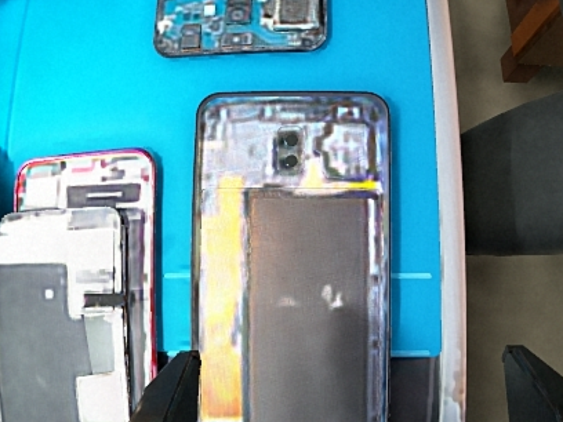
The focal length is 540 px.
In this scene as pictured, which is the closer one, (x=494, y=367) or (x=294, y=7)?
(x=294, y=7)

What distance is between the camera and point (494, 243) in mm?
320

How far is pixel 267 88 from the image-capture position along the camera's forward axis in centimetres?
22.1

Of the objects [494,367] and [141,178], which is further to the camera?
[494,367]

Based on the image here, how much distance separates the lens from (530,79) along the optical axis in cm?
91.9

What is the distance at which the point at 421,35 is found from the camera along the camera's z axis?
0.220m

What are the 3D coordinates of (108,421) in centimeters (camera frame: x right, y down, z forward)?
(-7.0, 8.2, 19.6)

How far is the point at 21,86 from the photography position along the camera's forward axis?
0.231m

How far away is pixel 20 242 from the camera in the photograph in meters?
0.207

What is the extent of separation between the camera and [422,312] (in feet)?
0.669

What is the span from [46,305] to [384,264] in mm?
136

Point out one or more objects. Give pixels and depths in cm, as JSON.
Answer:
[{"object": "disassembled phone screen", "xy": [55, 319], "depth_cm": 20.3}]

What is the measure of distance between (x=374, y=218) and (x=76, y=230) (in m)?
0.118

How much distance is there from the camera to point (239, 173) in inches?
8.36

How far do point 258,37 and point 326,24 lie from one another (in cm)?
2.9

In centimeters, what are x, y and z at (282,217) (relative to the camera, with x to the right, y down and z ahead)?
(0.0, 0.2, 21.0)

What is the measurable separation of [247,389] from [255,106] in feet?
0.368
